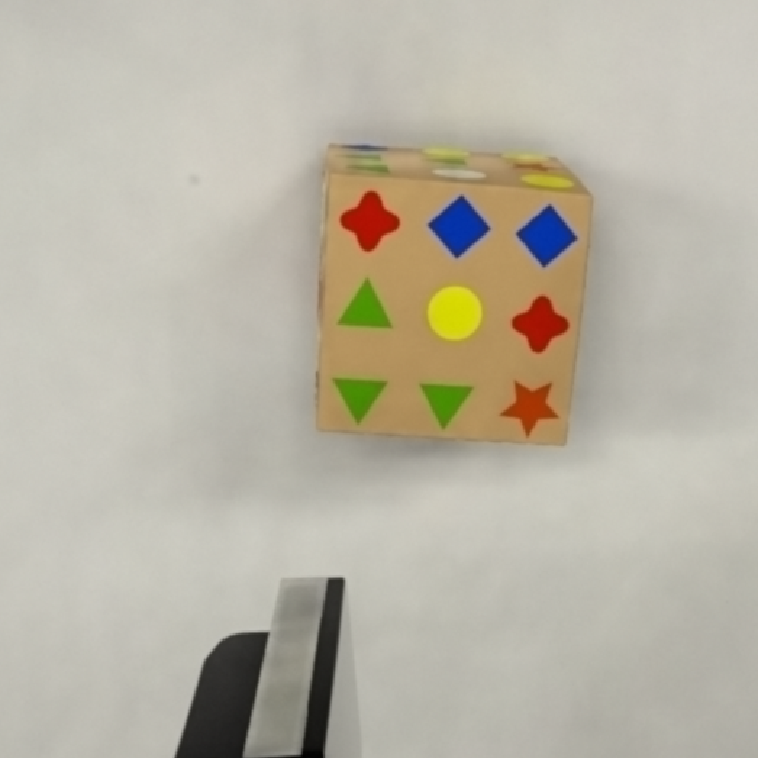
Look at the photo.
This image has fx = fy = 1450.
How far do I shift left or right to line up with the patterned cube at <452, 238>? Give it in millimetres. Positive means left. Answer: 29
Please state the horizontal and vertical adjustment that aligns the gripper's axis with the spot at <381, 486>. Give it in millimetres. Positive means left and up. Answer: 46, -61
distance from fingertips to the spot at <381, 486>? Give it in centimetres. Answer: 20.6
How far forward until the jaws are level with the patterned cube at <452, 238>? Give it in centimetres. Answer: 14.0
